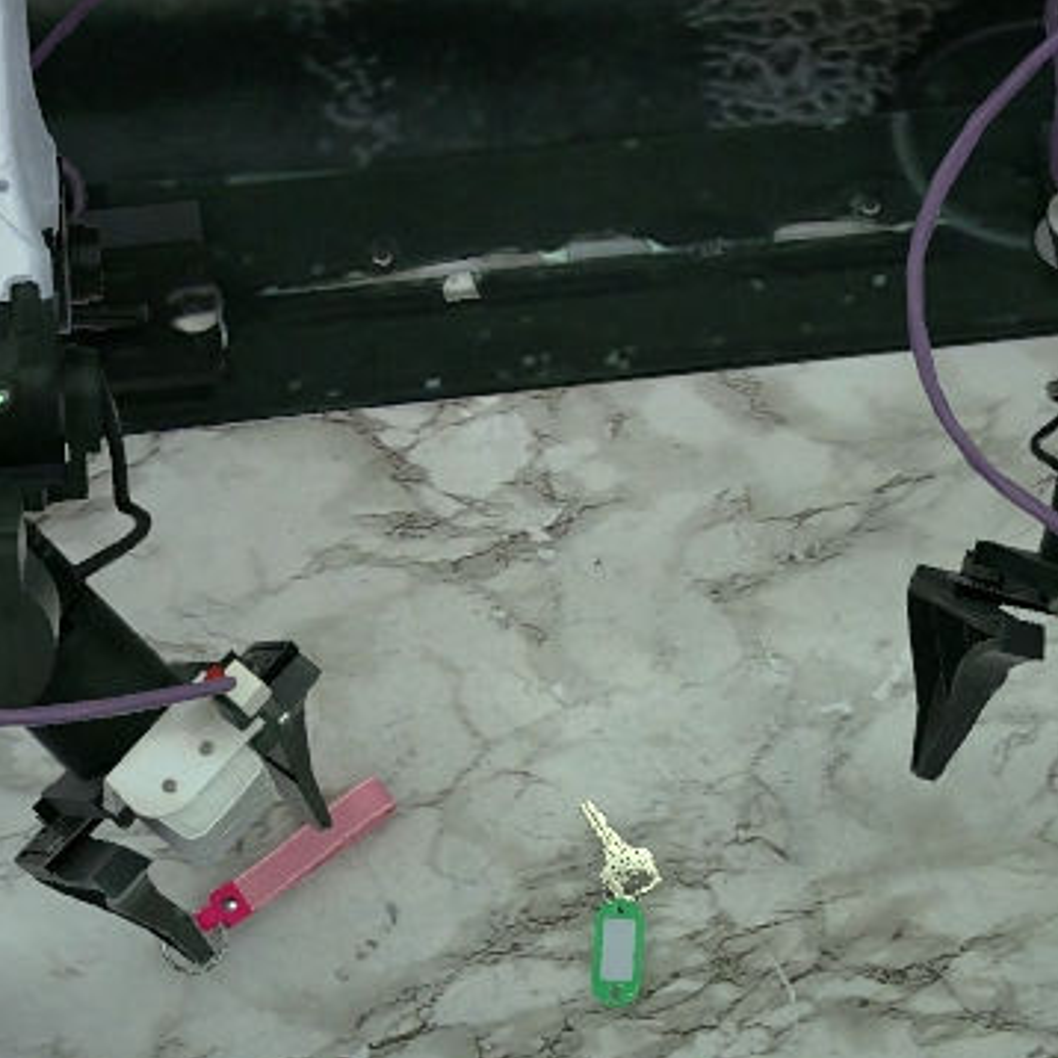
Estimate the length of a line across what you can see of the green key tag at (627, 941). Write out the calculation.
Real span ≈ 7.7 cm
Edges: (620, 836), (631, 1001)
Span in pixels = √((631 - 620)² + (1001 - 836)²) = 165 px
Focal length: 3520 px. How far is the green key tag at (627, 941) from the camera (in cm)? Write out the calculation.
Depth = focal length · real span / span in pixels = 3520 · 7.7 / 165 = 164.3 cm
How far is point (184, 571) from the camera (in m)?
1.646
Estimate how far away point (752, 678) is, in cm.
164.6
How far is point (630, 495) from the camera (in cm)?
167.6
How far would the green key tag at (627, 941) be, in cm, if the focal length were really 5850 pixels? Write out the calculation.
Depth = focal length · real span / span in pixels = 5850 · 7.7 / 165 = 273.0 cm
